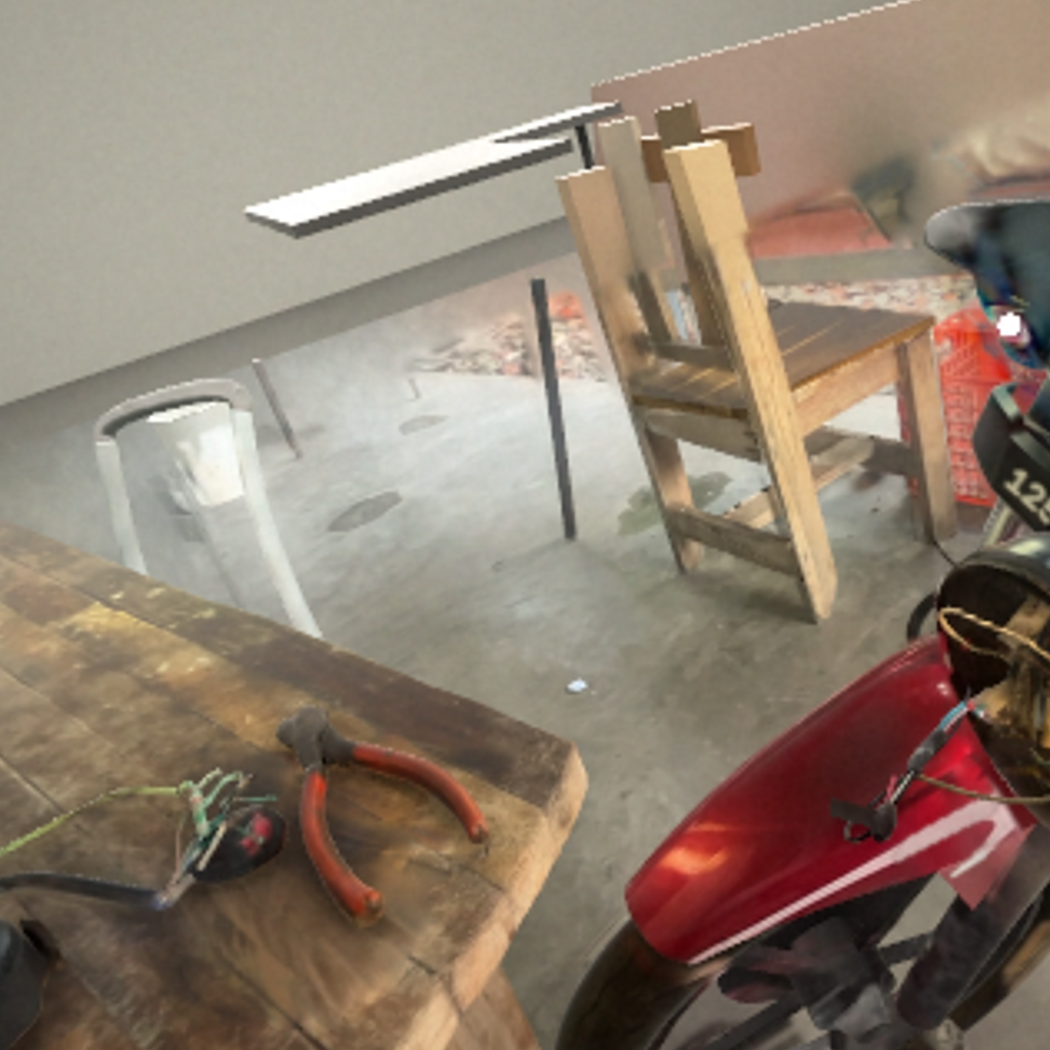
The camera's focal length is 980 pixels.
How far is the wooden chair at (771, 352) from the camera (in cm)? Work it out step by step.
True span ≈ 62.3 cm
Edge pixels: (625, 399), (900, 312)
Span in pixels = √((900 − 625)² + (399 − 312)²) = 288 px
Distance from the camera = focal length × true span / span in pixels = 980 × 62.3 / 288 = 212.0 cm
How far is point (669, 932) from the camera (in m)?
0.735
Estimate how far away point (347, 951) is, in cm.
38.7
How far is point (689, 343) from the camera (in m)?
2.088
